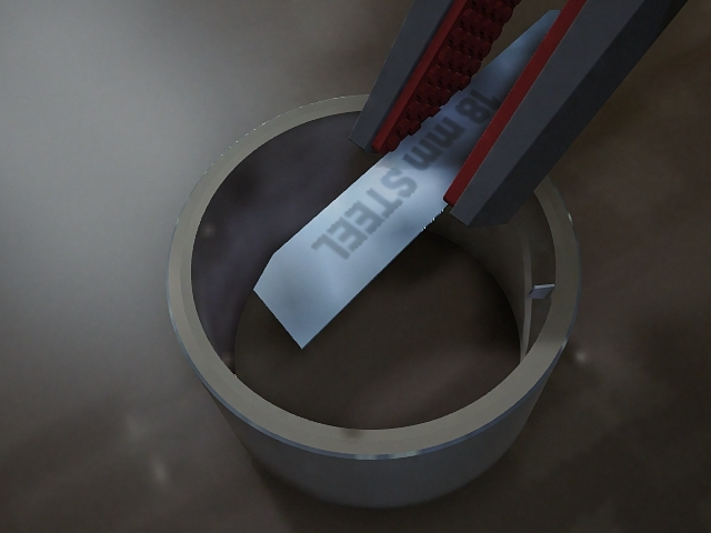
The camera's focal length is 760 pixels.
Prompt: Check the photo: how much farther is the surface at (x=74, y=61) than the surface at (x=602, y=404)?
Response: The depth of the surface at (x=74, y=61) minus the depth of the surface at (x=602, y=404) comes out to 6.4 cm.

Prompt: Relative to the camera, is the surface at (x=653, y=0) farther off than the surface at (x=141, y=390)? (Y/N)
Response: N.

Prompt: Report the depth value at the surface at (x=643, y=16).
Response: Relative to the camera, the surface at (x=643, y=16) sits at a depth of 12.5 cm.

